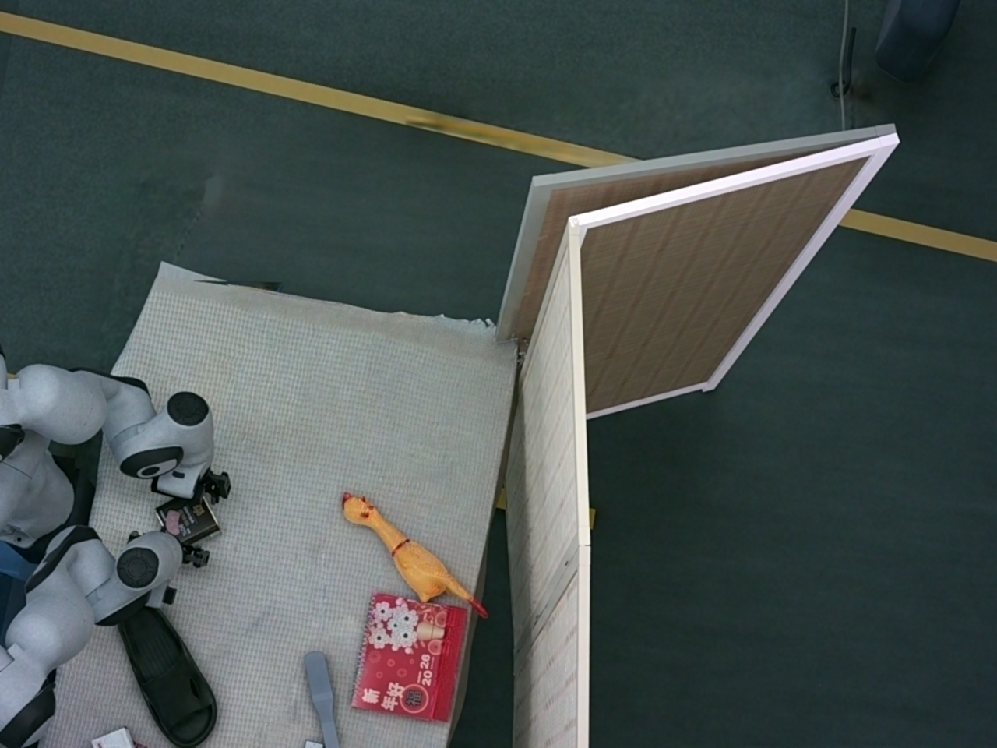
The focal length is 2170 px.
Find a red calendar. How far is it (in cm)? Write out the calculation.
Position in the image: (402, 650)
Edge pixels: (397, 714), (418, 600)
Span in pixels = sqrt((418 - 397)^2 + (714 - 600)^2) = 116 px
Physical span: about 21.0 cm
Depth = focal length * physical span / span in pixels = 2170 * 21.0 / 116 = 392.8 cm
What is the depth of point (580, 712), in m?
2.96
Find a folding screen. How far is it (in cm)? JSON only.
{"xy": [591, 249], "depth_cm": 331.3}
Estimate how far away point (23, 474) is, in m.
3.66
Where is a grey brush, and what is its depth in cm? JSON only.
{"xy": [321, 702], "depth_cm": 393.2}
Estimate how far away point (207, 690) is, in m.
3.93
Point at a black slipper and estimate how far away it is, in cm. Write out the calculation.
Position in the image: (172, 679)
Edge pixels: (141, 692), (194, 661)
Span in pixels = sqrt((194 - 141)^2 + (692 - 661)^2) = 61 px
Physical span: about 11.0 cm
Depth = focal length * physical span / span in pixels = 2170 * 11.0 / 61 = 391.3 cm
